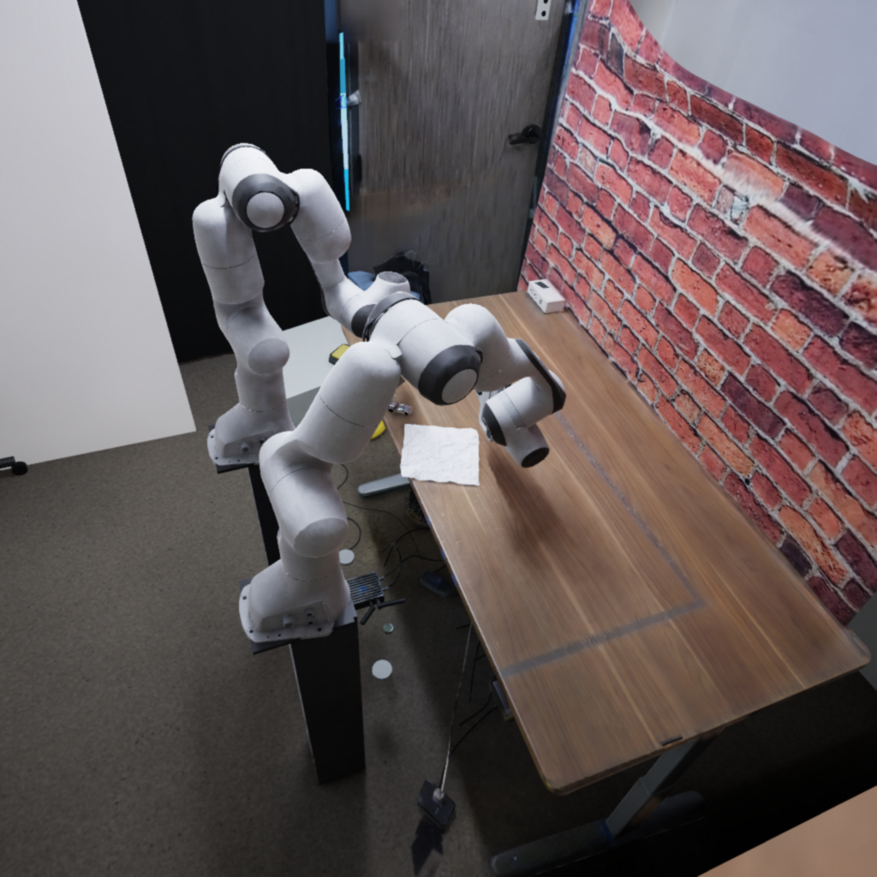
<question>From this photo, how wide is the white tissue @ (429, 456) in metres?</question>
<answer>0.20</answer>
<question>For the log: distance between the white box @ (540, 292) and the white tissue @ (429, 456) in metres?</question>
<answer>0.83</answer>
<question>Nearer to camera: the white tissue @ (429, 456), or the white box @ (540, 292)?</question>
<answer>white tissue</answer>
